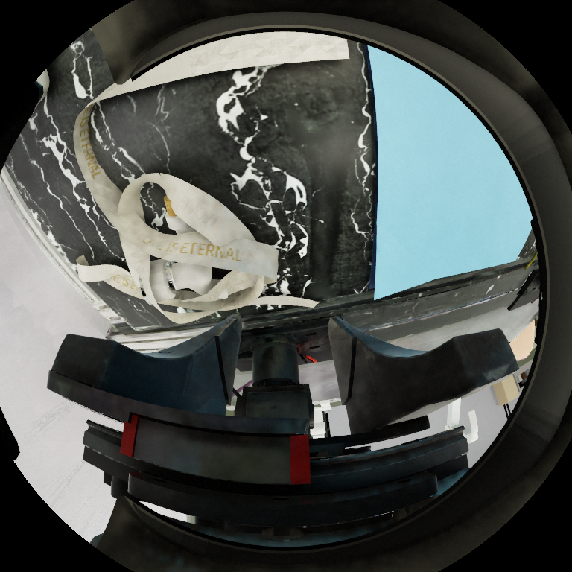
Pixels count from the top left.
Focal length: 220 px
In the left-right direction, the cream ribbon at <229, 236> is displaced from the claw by 0.038 m to the left.
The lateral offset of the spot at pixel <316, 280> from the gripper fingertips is 0.034 m to the right.
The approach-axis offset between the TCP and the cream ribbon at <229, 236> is 0.044 m.
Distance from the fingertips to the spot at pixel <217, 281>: 0.092 m.
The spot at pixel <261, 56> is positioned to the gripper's left.
